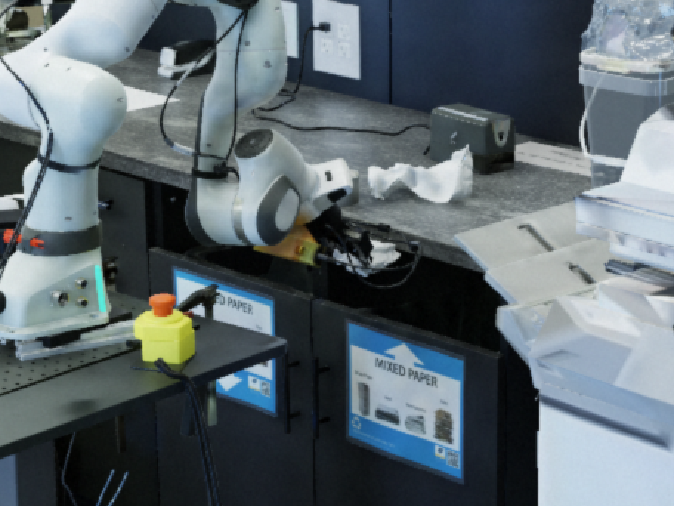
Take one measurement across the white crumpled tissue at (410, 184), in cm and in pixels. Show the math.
True span ≈ 18.8 cm
Edge pixels: (369, 193), (471, 171)
Apparent span = sqrt((471 - 369)^2 + (193 - 171)^2) = 104 px
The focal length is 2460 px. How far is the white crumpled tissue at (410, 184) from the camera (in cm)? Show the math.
Depth = focal length * true span / apparent span = 2460 * 18.8 / 104 = 444.7 cm
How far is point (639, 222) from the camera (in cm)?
351.6
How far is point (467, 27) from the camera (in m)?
4.80
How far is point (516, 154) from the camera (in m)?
4.62
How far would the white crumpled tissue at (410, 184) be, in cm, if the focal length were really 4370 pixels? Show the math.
Depth = focal length * true span / apparent span = 4370 * 18.8 / 104 = 790.0 cm
